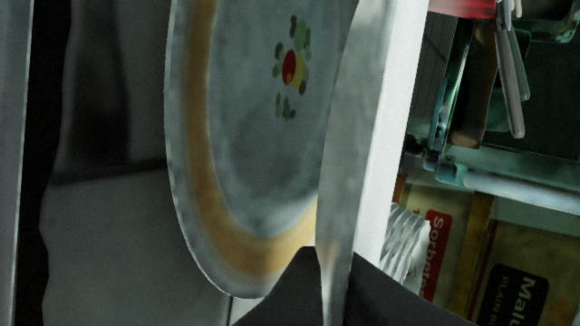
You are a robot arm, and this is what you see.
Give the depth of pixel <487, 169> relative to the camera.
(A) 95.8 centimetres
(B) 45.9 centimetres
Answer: (B) 45.9 centimetres
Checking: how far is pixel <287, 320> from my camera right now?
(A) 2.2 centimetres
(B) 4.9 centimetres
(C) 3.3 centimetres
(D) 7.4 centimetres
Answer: (B) 4.9 centimetres
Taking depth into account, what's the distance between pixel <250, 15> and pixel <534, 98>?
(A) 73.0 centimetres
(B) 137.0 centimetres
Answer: (A) 73.0 centimetres
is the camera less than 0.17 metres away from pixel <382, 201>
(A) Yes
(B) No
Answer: (B) No
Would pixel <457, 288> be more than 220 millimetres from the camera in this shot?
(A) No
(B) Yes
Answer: (B) Yes
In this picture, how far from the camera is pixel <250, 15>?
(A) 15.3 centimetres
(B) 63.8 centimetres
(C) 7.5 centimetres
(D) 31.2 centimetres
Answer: (A) 15.3 centimetres
